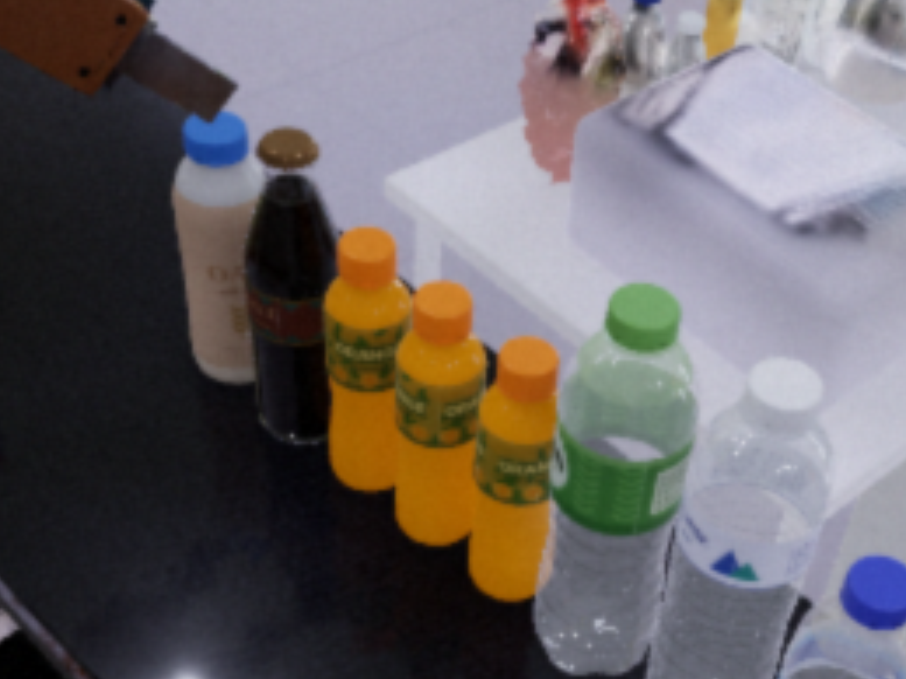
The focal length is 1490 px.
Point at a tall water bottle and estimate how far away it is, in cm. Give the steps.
Position in the image: (746, 614)
Endpoints: (668, 567), (797, 602)
Apparent size = √((797 − 668)² + (602 − 567)²) = 134 px
Actual size ≈ 5.8 cm
Distance from the camera = focal length × actual size ÷ apparent size = 1490 × 5.8 ÷ 134 = 64.5 cm
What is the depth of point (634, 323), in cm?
60.9
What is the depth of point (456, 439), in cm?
75.6
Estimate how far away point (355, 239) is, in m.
0.734
